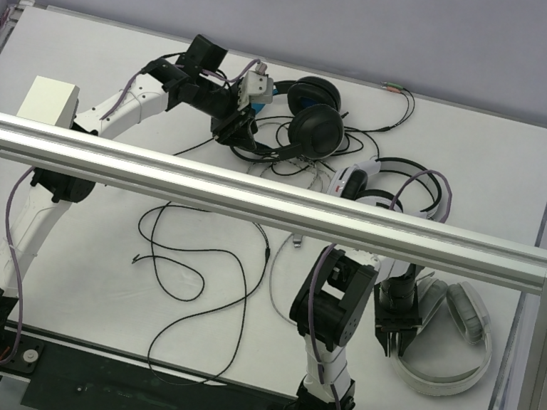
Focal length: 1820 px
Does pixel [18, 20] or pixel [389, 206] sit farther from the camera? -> The farther one is pixel [18, 20].
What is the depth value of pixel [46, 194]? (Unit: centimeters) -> Somewhere near 303 cm.
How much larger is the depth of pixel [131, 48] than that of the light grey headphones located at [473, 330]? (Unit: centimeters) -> About 48 cm.
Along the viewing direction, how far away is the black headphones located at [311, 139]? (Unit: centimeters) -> 335 cm.
